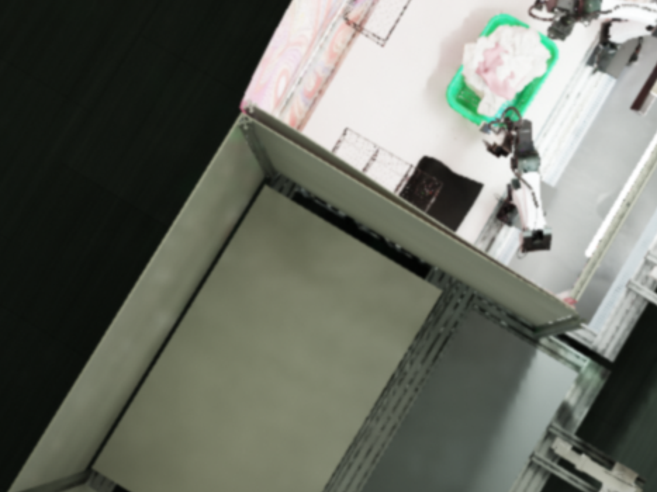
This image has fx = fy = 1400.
<question>Give the depth of the point at (192, 245) relative to the camera. Round it.</question>
<answer>14 ft</answer>
<question>Distance of the point at (208, 18) from the lens? Round it.</question>
<answer>18 ft</answer>
<question>How far do you reckon the point at (208, 18) is from the point at (358, 343)? Round it.</question>
<answer>5 ft</answer>
<question>Between the point at (643, 167) and the point at (192, 245), what's the distance? Round it.</question>
<answer>4 ft</answer>
<question>Seen from the camera, which is farther off, the point at (103, 187) or the point at (643, 167)?</question>
<answer>the point at (103, 187)</answer>
<question>distance camera the point at (432, 135)
Round it.</question>
<answer>16 ft</answer>
